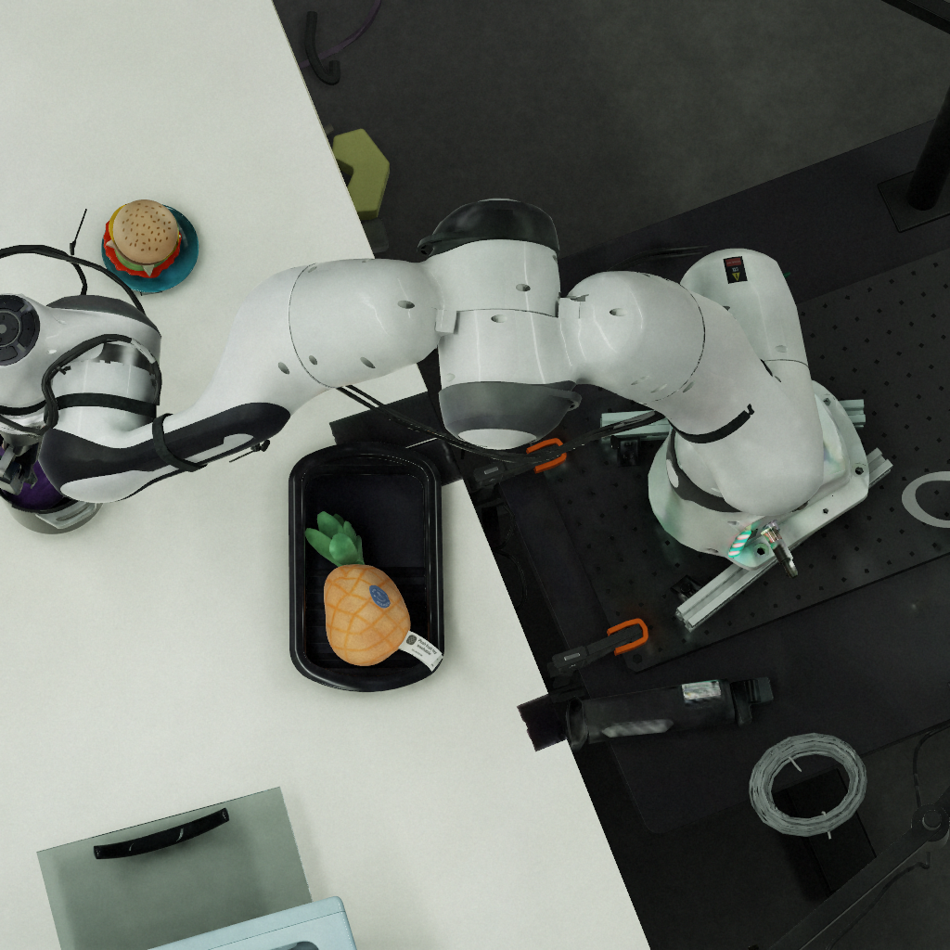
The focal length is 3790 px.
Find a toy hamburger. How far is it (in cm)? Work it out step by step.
Location: (143, 241)
Edges: (135, 275), (149, 199)
Size in the image = √((149 - 135)² + (275 - 199)²) = 77 px
Real size ≈ 8.1 cm
Distance from the camera = focal length × real size / size in the image = 3790 × 8.1 / 77 = 398.7 cm
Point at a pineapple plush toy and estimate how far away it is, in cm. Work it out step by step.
Location: (352, 629)
Edges: (325, 625), (392, 581)
Size in the image = √((392 - 325)² + (625 - 581)²) = 80 px
Real size ≈ 8.0 cm
Distance from the camera = focal length × real size / size in the image = 3790 × 8.0 / 80 = 379.0 cm
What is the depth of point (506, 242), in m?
3.268
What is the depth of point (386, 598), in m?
3.723
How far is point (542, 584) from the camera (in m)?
3.858
